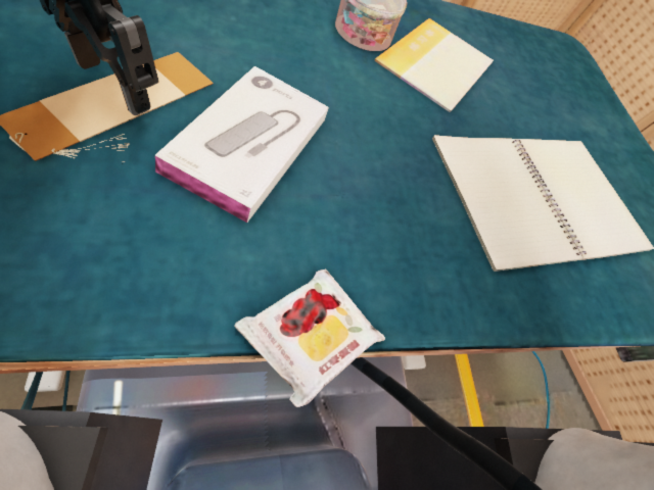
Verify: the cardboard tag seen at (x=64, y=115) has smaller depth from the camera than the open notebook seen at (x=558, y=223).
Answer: yes
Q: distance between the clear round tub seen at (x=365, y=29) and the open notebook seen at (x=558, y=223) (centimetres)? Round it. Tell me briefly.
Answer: Approximately 41 cm.
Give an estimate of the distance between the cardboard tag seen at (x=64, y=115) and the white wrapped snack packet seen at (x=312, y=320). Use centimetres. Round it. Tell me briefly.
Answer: Approximately 34 cm.
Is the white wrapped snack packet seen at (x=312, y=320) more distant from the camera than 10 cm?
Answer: yes
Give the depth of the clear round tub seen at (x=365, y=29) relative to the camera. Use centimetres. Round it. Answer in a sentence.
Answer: I'd say 53 cm.
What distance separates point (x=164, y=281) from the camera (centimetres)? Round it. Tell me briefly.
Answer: Around 31 cm.
